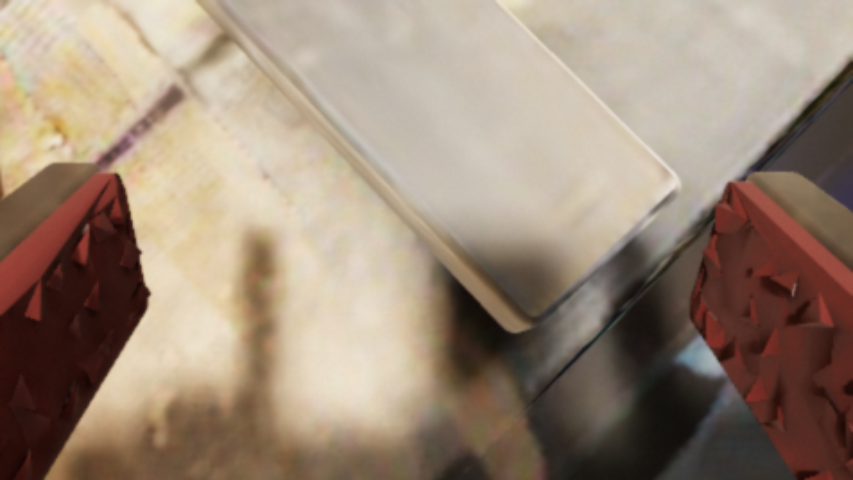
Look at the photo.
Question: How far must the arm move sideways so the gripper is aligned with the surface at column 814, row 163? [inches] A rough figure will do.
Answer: Around 3 inches to the right.

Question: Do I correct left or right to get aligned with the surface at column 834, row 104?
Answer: Looks like right.

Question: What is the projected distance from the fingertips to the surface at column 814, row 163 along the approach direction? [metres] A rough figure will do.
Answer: Roughly 0.06 metres.

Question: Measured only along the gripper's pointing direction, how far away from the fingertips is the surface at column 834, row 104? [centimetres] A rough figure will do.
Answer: About 7 centimetres, forward only.

